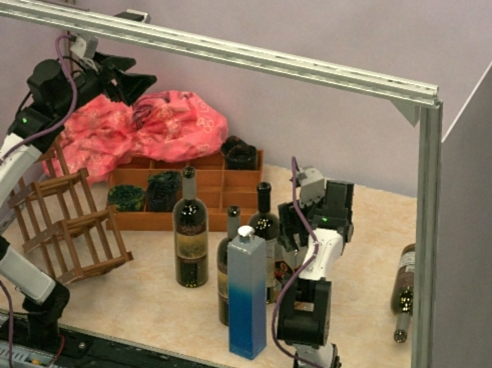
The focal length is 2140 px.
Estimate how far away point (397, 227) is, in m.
4.83
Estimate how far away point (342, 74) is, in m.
3.49
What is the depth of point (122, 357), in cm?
445.7
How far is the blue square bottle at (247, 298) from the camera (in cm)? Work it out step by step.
Actual span ≈ 7.9 cm
Edges: (228, 298), (266, 298)
Span in the image = 266 - 228 = 38 px
Distance from the camera = focal length · actual span / span in the image = 2140 · 7.9 / 38 = 444.9 cm
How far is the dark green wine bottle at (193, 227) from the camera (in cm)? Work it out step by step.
Actual span ≈ 7.4 cm
Edges: (173, 228), (208, 227)
Span in the image = √((208 - 173)² + (228 - 227)²) = 35 px
Distance from the camera = focal length · actual span / span in the image = 2140 · 7.4 / 35 = 452.5 cm
